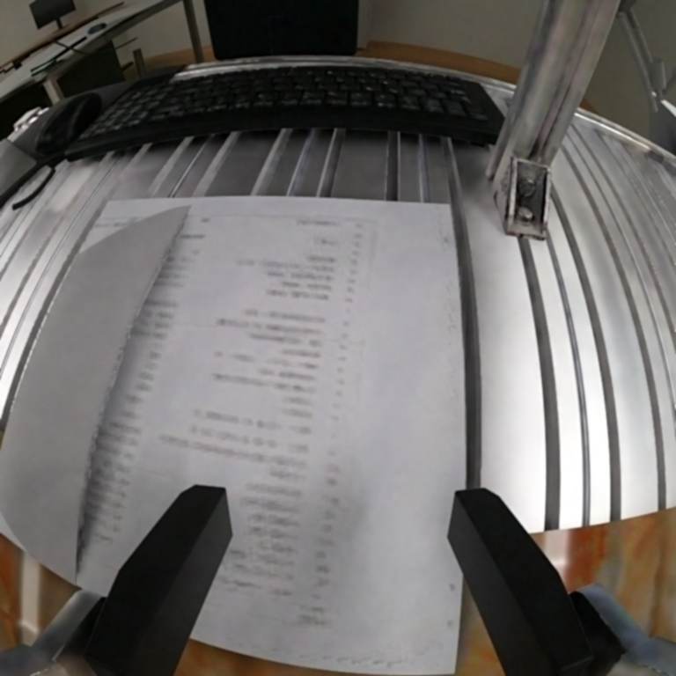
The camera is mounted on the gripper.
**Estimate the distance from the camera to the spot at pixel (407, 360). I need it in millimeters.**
142 mm

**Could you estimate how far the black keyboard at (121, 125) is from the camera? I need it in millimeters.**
211 mm

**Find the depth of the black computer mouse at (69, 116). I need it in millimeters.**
225 mm

